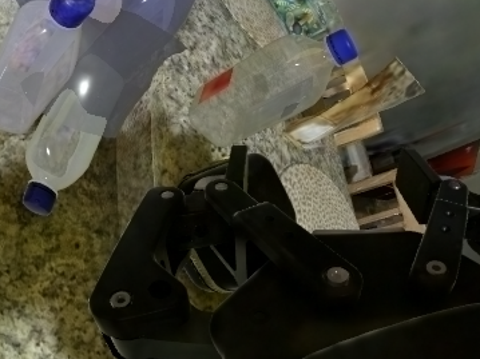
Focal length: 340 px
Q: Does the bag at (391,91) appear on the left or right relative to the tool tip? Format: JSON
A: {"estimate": "right"}
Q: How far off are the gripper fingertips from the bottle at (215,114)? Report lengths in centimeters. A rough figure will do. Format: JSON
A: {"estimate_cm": 18}
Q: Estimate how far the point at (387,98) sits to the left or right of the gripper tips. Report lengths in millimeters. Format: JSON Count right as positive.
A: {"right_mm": 172}
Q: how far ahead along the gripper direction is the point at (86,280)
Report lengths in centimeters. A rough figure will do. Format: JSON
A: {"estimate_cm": 6}
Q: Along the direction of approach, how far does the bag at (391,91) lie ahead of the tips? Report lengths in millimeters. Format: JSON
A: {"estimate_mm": 359}
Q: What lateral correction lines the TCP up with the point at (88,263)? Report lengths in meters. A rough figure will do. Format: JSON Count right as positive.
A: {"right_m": -0.22}
